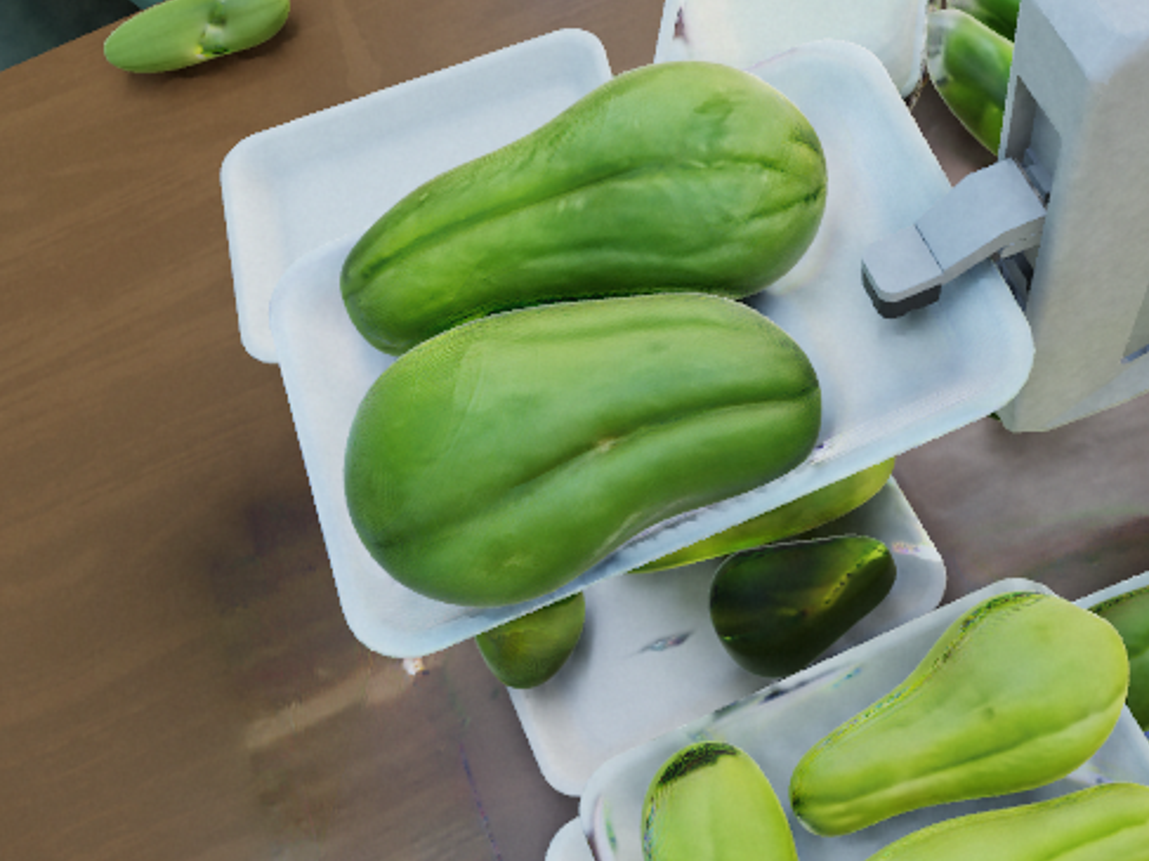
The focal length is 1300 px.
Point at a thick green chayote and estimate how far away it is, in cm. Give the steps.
Position in the image: (520, 463)
Edge pixels: (356, 532), (776, 323)
Size in the image = sqrt((776 - 356)^2 + (532 - 323)^2) = 469 px
Physical size ≈ 12.2 cm
Depth = focal length * physical size / size in the image = 1300 * 12.2 / 469 = 33.8 cm
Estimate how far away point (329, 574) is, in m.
0.650
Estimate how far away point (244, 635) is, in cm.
64.4
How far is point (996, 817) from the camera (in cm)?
45.9
